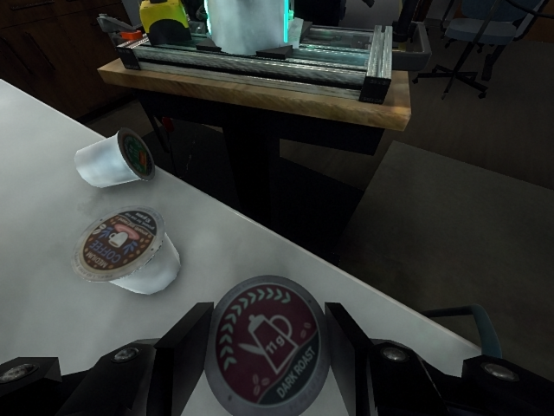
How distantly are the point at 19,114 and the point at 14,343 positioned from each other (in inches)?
13.20

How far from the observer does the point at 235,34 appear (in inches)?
14.18

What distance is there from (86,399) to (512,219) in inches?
70.27

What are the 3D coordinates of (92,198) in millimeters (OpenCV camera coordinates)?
(-176, -9, 209)

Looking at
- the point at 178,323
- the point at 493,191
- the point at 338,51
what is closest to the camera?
the point at 178,323

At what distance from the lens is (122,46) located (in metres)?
0.421

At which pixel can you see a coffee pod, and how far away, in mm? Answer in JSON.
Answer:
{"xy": [112, 247], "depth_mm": 124}

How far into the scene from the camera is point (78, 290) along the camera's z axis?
15.6 cm

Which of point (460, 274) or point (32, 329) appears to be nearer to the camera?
point (32, 329)

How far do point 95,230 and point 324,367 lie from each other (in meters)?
0.144

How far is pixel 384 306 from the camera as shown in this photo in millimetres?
147

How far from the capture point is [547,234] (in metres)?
1.157

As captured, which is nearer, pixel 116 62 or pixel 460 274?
pixel 116 62

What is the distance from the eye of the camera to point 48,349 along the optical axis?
0.134 m

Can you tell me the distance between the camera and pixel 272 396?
0.251 ft

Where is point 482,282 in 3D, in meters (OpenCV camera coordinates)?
(0.946, 0.341, 1.010)

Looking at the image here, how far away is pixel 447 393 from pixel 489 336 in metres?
0.129

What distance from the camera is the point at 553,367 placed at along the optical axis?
0.816 m
